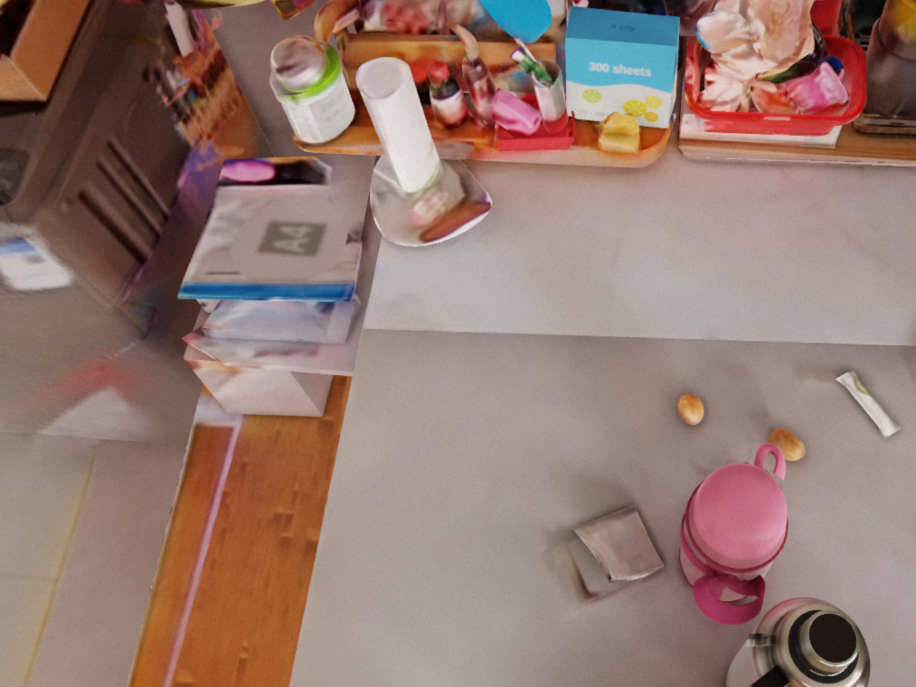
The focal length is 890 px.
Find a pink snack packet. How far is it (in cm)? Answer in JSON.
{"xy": [827, 89], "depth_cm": 104.5}
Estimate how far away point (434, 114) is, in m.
1.169
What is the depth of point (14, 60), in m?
1.096
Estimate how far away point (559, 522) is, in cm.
94.7
